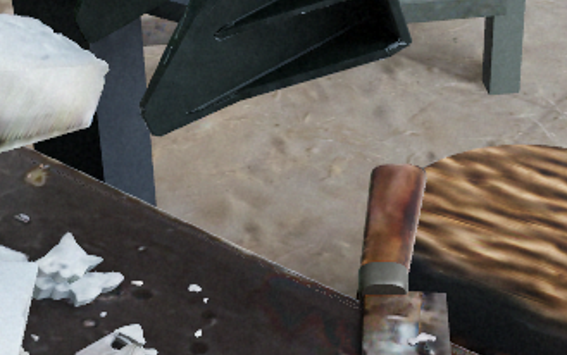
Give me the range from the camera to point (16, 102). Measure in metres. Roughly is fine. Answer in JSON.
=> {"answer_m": 0.37}
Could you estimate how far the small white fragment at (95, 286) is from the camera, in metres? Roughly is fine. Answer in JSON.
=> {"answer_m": 0.48}
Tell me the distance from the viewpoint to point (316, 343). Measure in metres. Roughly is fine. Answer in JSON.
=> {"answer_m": 0.46}
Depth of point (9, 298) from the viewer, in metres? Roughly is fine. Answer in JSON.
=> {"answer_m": 0.44}
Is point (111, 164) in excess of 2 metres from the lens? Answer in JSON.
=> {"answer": false}
